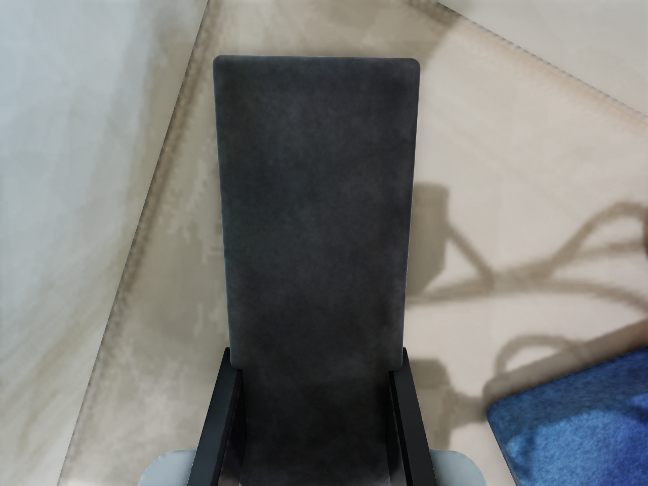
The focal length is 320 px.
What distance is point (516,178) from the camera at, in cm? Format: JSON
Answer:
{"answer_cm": 11.9}
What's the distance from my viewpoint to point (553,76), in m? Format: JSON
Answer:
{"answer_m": 0.109}
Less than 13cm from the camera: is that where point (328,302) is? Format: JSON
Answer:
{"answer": true}
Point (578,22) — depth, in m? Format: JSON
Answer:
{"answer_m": 0.084}
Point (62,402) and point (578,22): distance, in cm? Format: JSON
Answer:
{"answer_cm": 21.2}
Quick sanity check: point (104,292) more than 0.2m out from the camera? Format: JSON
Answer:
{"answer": false}
